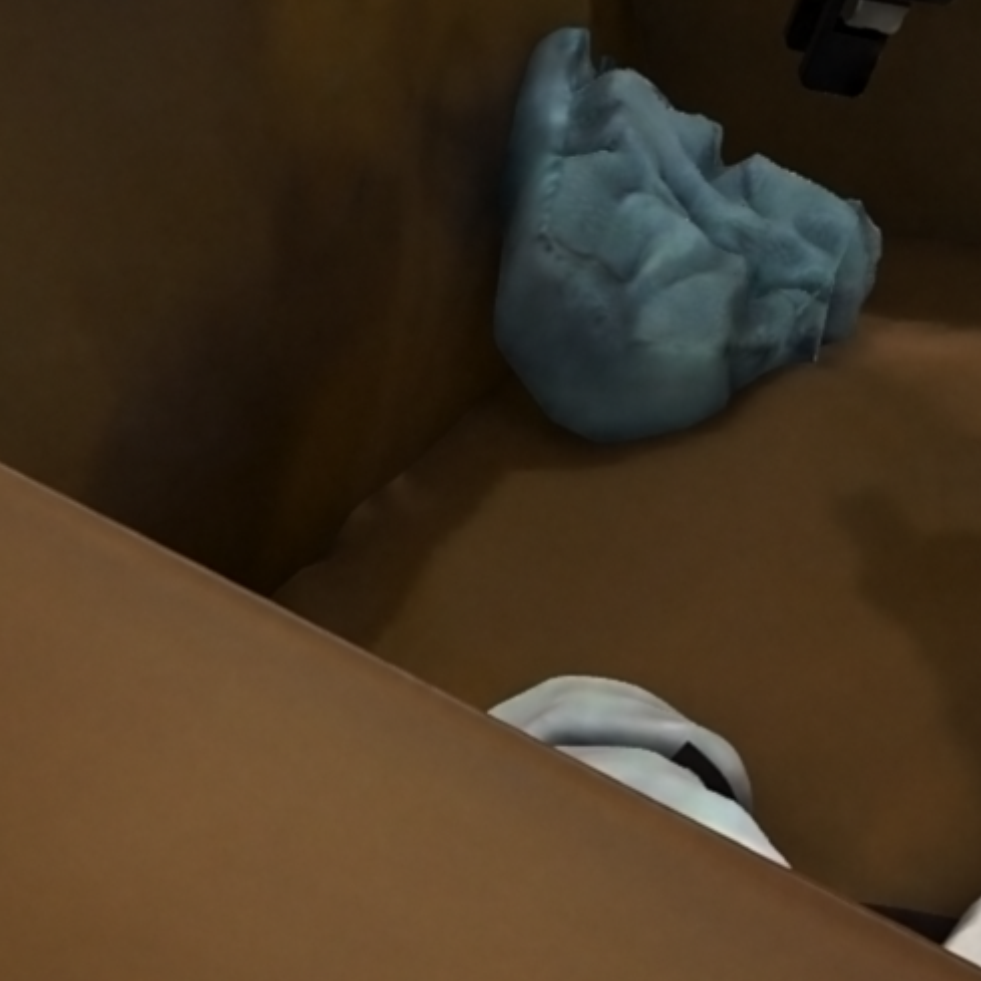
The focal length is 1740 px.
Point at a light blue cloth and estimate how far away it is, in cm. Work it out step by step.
Pixel: (598, 175)
Edges: (501, 181), (788, 363)
Apparent size = sqrt((788 - 501)^2 + (363 - 181)^2) = 340 px
Real size ≈ 13.1 cm
Distance = focal length * real size / apparent size = 1740 * 13.1 / 340 = 67.0 cm
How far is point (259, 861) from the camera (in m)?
0.243
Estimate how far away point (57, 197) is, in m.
0.504
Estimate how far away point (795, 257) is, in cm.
66.7
